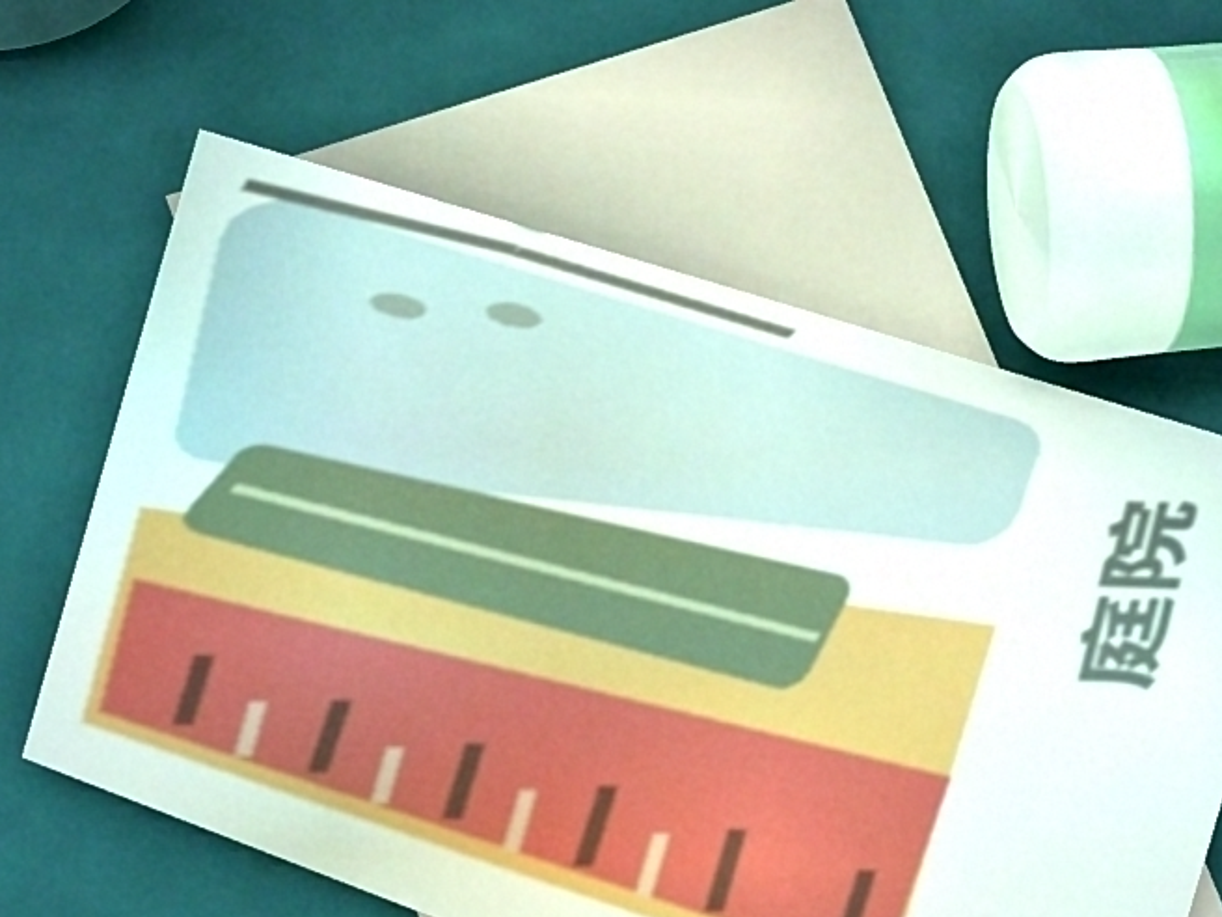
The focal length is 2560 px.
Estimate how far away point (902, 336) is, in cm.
32.3
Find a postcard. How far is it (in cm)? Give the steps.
Pixel: (721, 589)
Opposite edges: (100, 476), (1217, 811)
Span in the image = √((1217 − 100)² + (811 − 476)²) = 1166 px
Actual span ≈ 13.9 cm
Distance from the camera = focal length × actual span / span in the image = 2560 × 13.9 / 1166 = 30.5 cm
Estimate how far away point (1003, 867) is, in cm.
29.9
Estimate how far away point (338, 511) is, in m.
0.309
